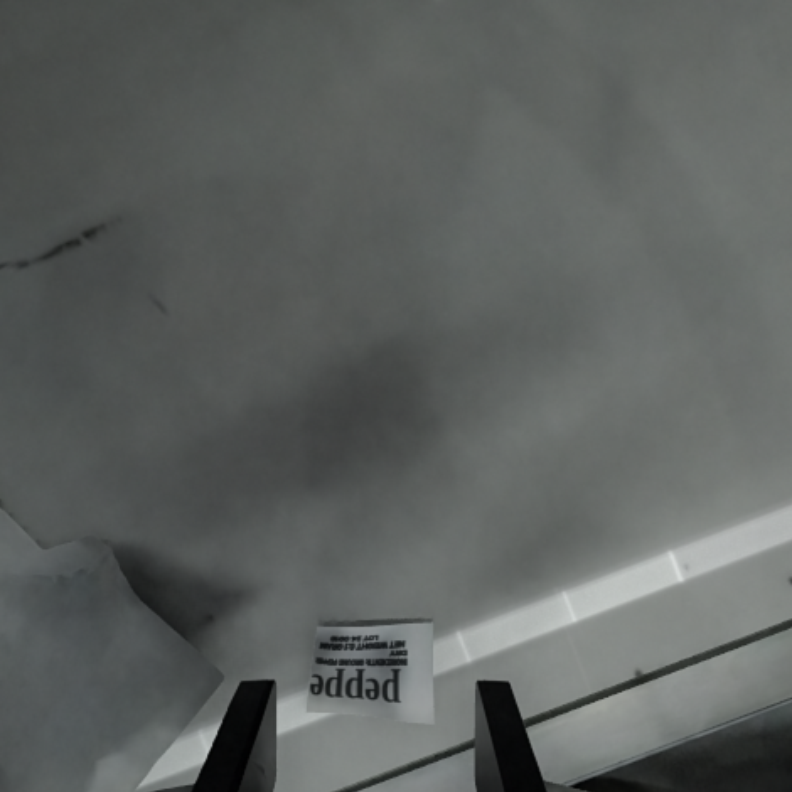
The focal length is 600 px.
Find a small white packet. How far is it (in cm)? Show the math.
Position in the image: (353, 663)
Opposite edges: (310, 673), (433, 673)
Span in the image = 433 - 310 = 123 px
Physical span ≈ 2.9 cm
Depth = focal length * physical span / span in the image = 600 * 2.9 / 123 = 14.1 cm
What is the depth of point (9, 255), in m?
0.141
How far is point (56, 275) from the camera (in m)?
0.141
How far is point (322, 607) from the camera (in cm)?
14.3
